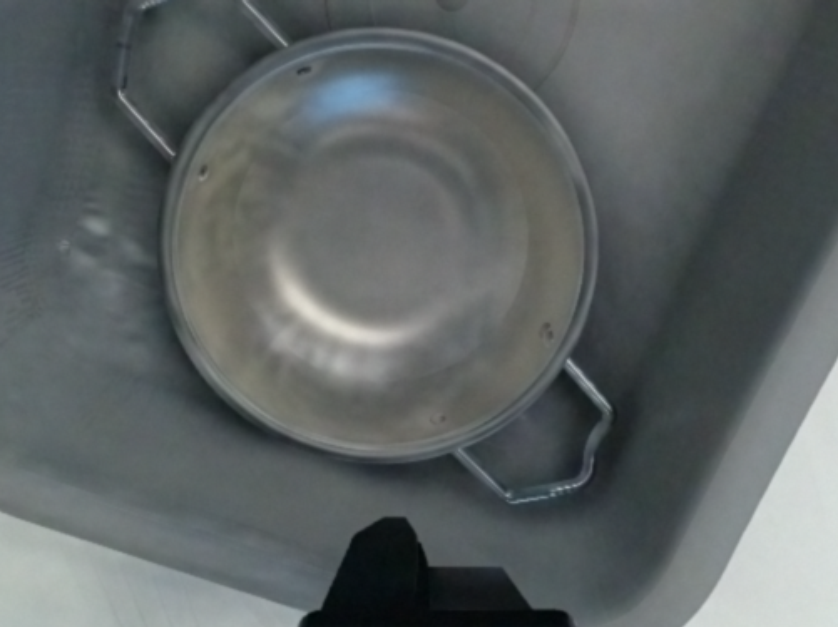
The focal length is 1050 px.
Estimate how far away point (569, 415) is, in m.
0.272
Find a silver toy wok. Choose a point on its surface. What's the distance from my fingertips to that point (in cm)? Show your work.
Where the fingertips would meet: at (423, 589), depth ≈ 17.3 cm
Silver toy wok: at (402, 199), depth ≈ 25.8 cm
Forward = object depth - fingertip depth = 25.8 - 17.3 = 8.5 cm
Right of the fingertips ≈ -0.4 cm
Down from the fingertips ≈ -8.0 cm
Straight-line distance = √(forward² + right² + down²) = √(8.5² + (-0.4)² + (-8.0)²) = 11.7 cm
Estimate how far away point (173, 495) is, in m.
0.218
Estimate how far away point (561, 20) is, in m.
0.245
